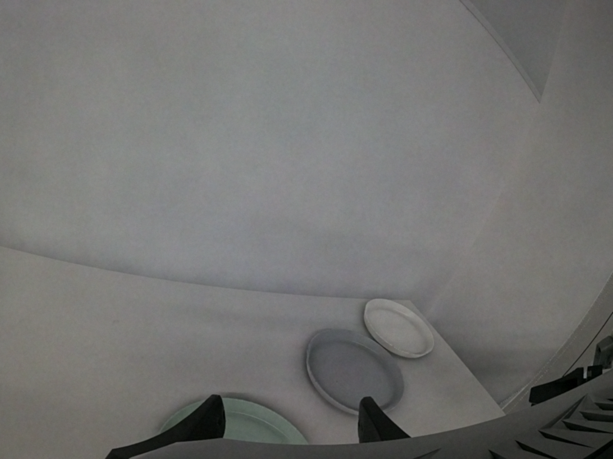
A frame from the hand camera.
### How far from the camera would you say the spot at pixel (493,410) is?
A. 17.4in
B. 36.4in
A.

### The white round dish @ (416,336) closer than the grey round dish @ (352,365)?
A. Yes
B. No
B.

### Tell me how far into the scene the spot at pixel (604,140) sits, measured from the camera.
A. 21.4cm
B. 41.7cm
B.

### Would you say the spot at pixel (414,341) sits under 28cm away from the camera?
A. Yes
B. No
B.

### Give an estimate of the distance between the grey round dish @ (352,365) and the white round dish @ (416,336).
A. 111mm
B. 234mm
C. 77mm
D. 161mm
B.

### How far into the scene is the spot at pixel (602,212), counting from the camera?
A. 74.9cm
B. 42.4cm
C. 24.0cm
B.

